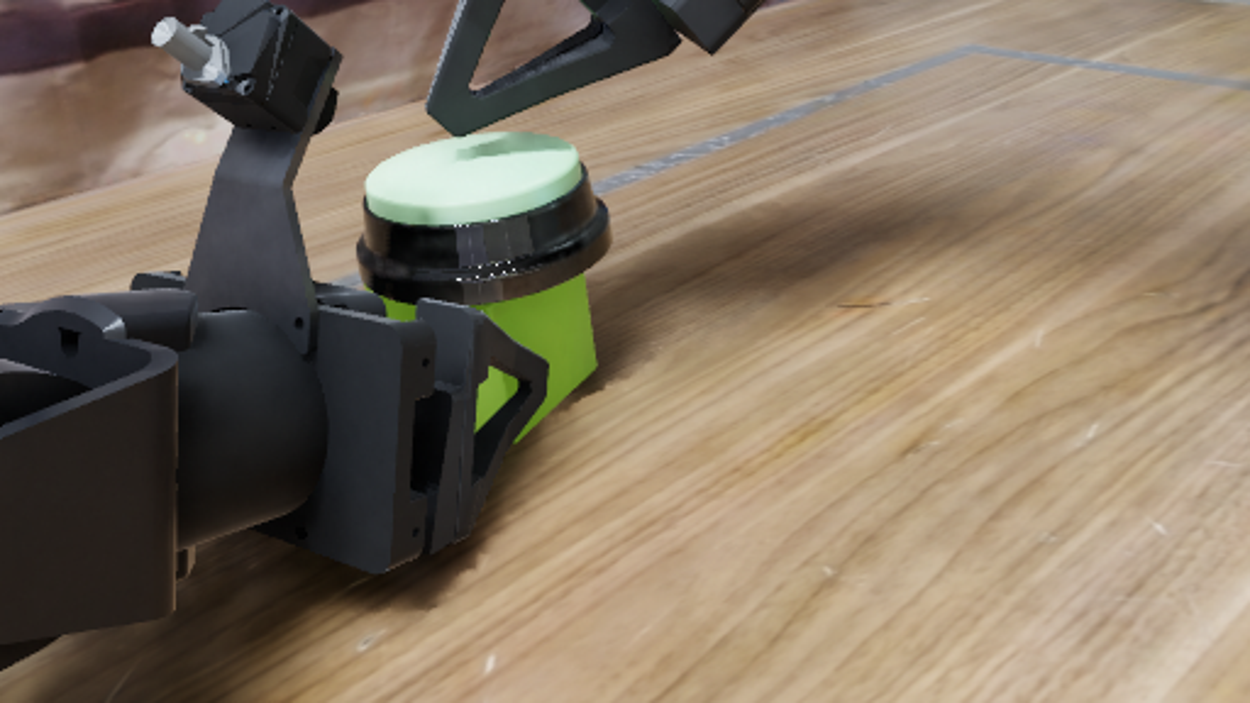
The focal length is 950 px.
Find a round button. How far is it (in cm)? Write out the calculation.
Location: (494, 245)
Endpoints: (364, 218), (609, 218)
Size in the image = 609 - 364 = 245 px
Real size ≈ 8.0 cm
Distance = focal length * real size / size in the image = 950 * 8.0 / 245 = 31.0 cm
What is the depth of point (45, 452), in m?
0.17
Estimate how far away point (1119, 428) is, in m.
0.30
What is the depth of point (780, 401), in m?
0.34
